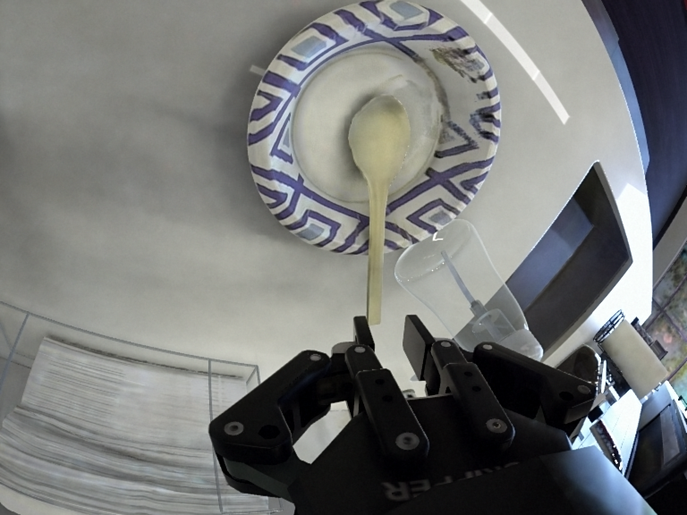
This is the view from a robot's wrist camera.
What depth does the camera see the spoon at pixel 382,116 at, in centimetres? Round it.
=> 17 centimetres
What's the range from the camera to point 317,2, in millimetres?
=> 120 millimetres
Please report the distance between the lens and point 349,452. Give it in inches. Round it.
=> 3 inches
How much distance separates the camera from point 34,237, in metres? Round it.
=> 0.14 metres
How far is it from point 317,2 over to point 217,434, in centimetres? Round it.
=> 19 centimetres
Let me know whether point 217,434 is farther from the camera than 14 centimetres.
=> no
